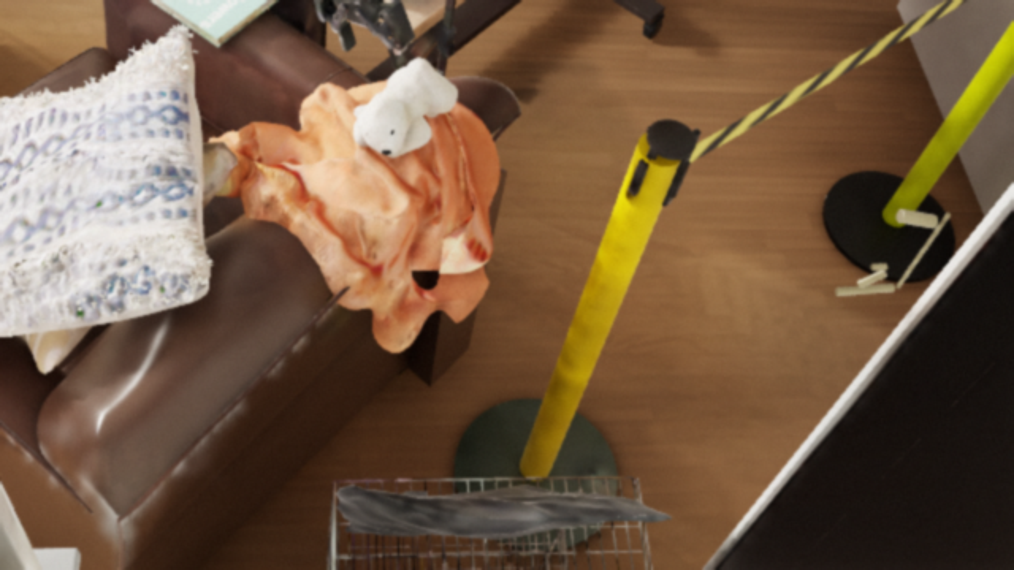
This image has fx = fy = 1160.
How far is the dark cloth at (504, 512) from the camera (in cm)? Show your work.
True size ≈ 43.9 cm
Opposite edges: (341, 512), (660, 512)
Size in pixels = 660 - 341 = 319 px
Distance from the camera = focal length * true size / size in pixels = 1160 * 43.9 / 319 = 159.6 cm
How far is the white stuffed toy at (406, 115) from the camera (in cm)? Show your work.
True size ≈ 9.4 cm
Opposite edges: (383, 90), (429, 140)
Size in pixels = sqrt((429 - 383)^2 + (140 - 90)^2) = 68 px
Distance from the camera = focal length * true size / size in pixels = 1160 * 9.4 / 68 = 160.4 cm
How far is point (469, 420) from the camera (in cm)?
244.6
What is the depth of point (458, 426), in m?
2.43
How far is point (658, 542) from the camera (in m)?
2.36
